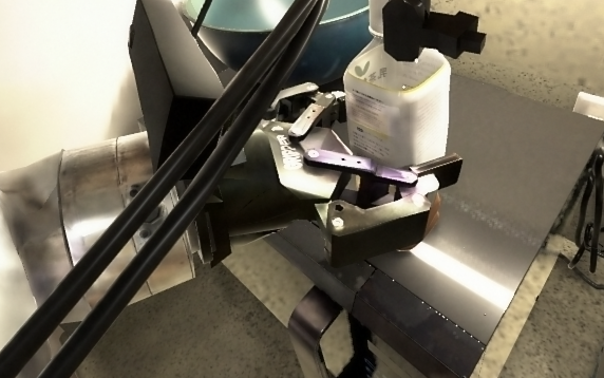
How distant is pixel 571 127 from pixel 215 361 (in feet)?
1.77

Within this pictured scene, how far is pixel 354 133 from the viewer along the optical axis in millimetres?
278

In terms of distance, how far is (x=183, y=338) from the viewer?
2.106 feet

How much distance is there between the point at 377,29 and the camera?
216mm

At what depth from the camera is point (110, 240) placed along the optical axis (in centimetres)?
8.0

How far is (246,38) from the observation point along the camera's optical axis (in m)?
0.40

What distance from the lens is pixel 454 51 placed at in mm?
62

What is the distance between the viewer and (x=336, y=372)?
0.51 meters

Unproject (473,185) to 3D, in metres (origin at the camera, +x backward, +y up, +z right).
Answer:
(-0.377, 0.013, 0.164)

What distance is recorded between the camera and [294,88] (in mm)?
301

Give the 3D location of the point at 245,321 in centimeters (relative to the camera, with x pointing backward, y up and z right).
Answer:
(-64.1, -17.4, -8.0)

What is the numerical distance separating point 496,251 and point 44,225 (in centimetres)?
30.9

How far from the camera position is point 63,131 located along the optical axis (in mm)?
515

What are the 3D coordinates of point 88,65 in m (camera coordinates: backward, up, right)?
(-0.491, 0.169, -0.275)
